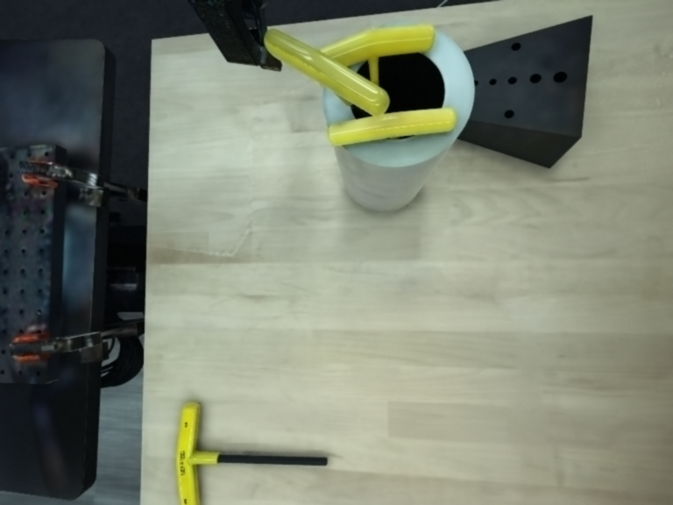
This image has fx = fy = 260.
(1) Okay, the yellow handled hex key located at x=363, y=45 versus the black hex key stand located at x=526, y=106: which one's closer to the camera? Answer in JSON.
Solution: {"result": "yellow handled hex key"}
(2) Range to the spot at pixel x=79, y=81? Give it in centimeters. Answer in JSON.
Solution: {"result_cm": 35.5}
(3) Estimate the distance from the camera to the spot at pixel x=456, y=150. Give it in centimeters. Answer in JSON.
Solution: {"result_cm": 32.5}
